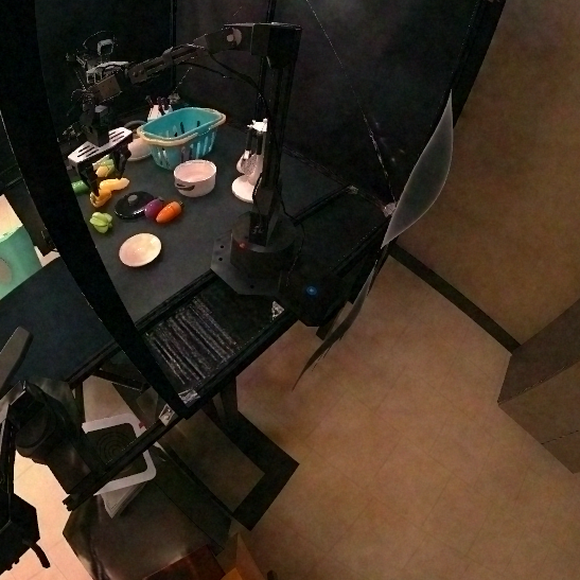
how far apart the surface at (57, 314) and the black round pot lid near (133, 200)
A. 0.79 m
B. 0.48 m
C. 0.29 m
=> B.
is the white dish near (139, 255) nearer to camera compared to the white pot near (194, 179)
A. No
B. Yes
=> B.
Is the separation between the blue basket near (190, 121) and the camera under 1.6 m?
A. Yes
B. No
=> A.
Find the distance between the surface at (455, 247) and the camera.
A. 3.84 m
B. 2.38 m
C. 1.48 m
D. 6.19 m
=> C.
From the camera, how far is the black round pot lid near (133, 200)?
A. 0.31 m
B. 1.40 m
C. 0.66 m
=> C.
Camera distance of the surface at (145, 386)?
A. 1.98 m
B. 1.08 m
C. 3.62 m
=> B.
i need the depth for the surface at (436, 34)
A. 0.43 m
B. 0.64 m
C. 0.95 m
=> A.
